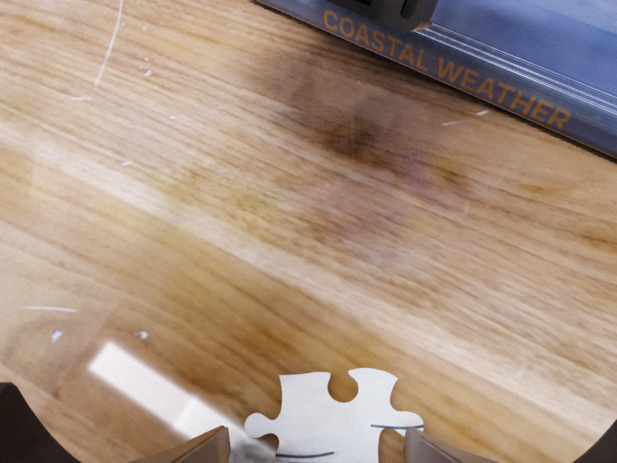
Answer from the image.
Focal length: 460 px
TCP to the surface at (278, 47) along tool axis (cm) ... 15.5
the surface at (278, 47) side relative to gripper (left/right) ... left
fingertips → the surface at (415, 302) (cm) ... 6.1
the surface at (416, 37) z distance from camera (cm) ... 21.3
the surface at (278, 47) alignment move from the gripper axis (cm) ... left: 2.1 / up: 10.5
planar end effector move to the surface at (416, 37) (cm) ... right: 4.6 / up: 11.2
